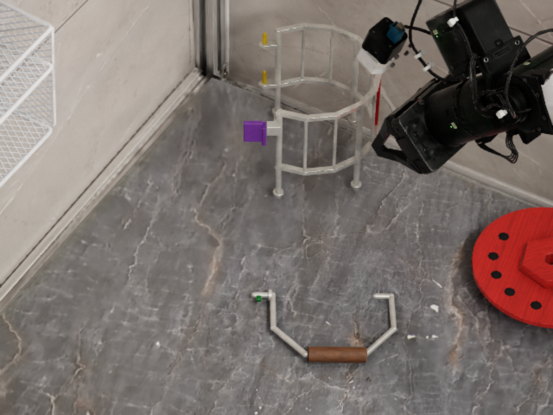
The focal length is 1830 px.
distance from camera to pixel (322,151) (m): 2.07
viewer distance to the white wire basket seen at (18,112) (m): 1.68
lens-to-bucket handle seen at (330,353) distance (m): 1.85
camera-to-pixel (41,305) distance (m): 1.91
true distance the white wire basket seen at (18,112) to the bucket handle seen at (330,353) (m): 0.41
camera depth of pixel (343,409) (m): 1.82
